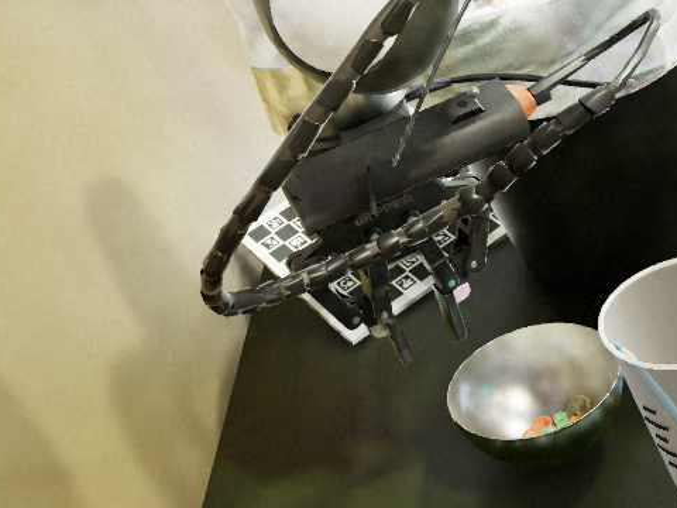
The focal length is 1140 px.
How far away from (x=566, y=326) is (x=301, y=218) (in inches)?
12.18

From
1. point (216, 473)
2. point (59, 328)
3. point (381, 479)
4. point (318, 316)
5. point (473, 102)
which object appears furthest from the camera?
point (318, 316)

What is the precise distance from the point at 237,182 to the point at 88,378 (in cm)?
44.7

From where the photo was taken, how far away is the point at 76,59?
3.033 ft

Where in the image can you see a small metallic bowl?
(502, 377)

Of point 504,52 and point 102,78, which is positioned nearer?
point 504,52

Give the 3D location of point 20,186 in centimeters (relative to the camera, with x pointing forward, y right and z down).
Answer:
(78.7, -22.1, -4.7)

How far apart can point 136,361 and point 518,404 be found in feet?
0.96

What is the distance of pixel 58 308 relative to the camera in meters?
0.79

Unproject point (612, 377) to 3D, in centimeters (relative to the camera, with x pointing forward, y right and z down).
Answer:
(81.1, 19.3, 8.7)

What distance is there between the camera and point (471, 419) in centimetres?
83.3

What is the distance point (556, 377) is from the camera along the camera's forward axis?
0.85 metres

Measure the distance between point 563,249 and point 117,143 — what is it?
15.00 inches

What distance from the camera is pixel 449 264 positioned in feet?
2.41

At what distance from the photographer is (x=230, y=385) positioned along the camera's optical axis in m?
1.05

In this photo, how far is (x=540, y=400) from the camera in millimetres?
853

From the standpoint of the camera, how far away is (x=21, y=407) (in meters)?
0.72

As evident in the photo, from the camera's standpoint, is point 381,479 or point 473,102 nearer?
point 473,102
